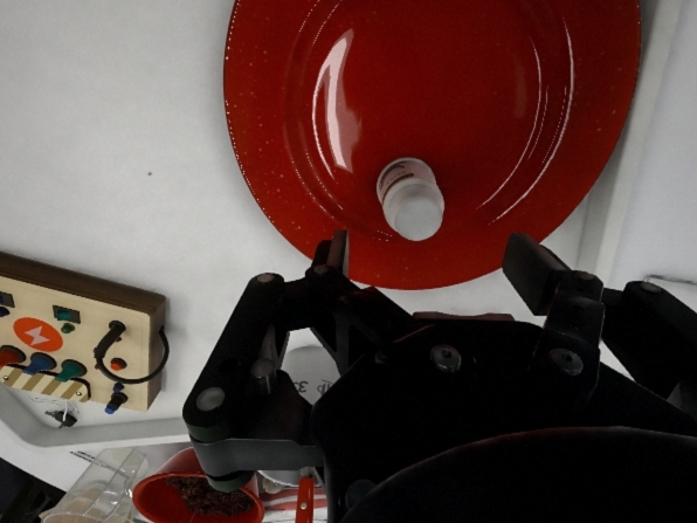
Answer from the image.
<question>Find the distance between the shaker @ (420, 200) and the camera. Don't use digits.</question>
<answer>Seven inches.</answer>
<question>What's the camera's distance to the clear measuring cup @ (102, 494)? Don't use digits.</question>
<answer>Fourteen inches.</answer>
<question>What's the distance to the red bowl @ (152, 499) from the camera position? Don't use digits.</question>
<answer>Seventeen inches.</answer>
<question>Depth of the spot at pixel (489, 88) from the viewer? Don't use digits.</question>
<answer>Nine inches.</answer>
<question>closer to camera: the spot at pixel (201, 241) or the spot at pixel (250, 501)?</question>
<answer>The spot at pixel (201, 241).</answer>
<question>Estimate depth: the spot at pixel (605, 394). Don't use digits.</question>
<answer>Three inches.</answer>
